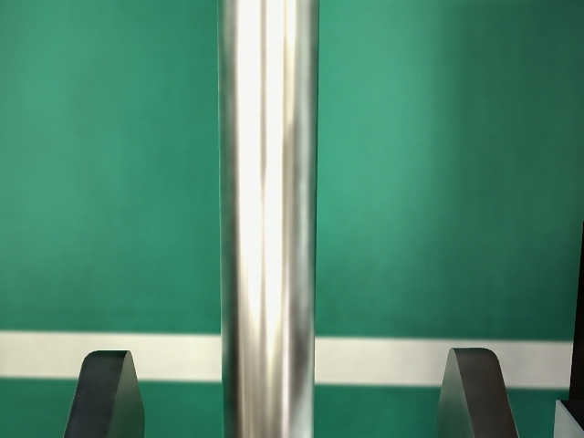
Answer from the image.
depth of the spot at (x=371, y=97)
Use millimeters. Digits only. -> 184
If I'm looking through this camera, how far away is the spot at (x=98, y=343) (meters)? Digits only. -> 0.199
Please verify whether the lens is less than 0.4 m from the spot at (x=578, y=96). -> Yes
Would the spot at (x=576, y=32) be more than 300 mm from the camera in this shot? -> No
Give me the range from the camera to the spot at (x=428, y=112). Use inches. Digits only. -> 7.3
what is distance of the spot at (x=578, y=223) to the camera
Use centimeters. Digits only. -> 18.8
